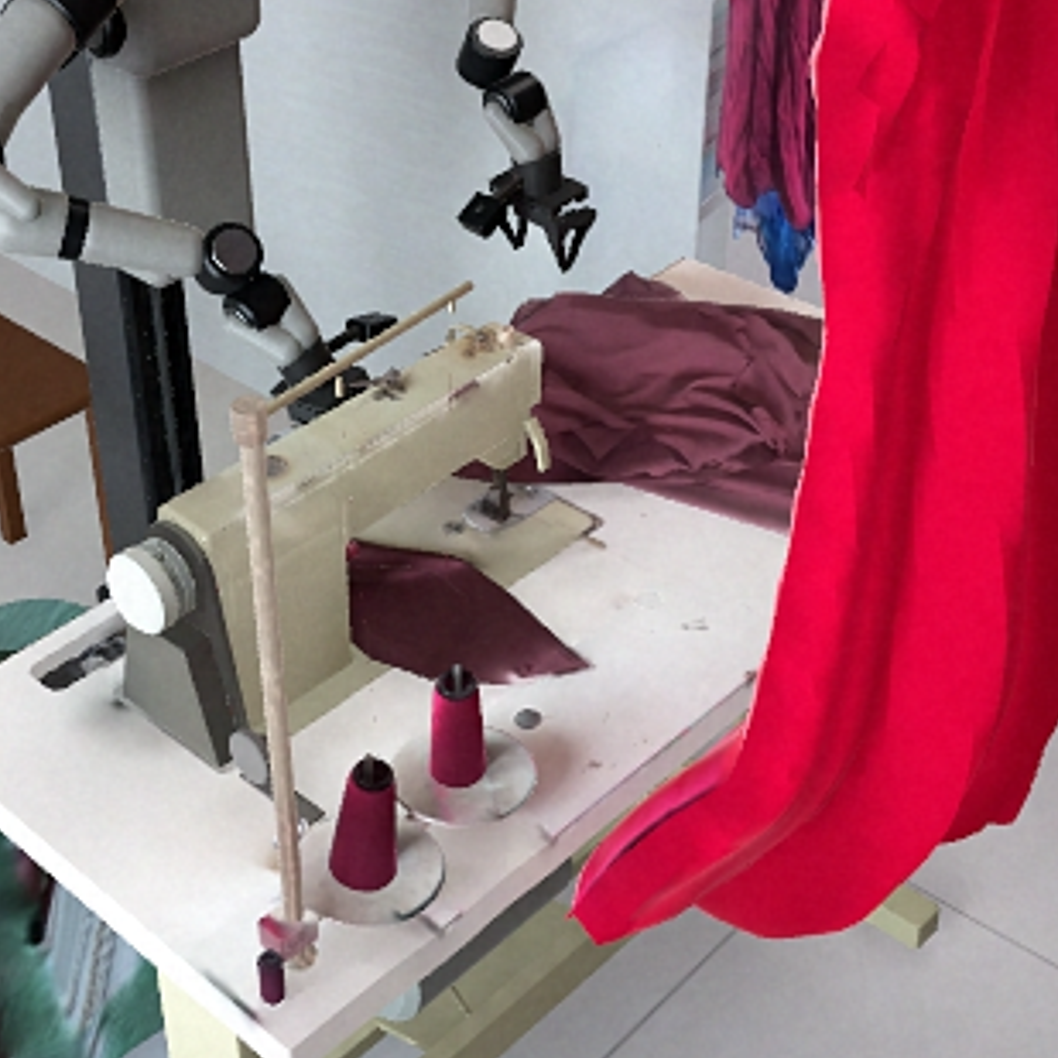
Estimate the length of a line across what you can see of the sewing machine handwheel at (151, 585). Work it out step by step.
True span ≈ 7.4 cm
Opposite edges: (132, 548), (171, 624)
Span in pixels = √((171 - 132)² + (624 - 548)²) = 85 px
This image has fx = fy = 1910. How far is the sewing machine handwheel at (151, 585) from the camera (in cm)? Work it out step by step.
Distance from the camera = focal length × true span / span in pixels = 1910 × 7.4 / 85 = 166.3 cm
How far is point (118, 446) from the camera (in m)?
2.573
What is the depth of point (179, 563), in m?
1.662
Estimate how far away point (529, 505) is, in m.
2.031
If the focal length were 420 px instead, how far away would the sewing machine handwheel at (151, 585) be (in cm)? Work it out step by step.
Distance from the camera = focal length × true span / span in pixels = 420 × 7.4 / 85 = 36.6 cm
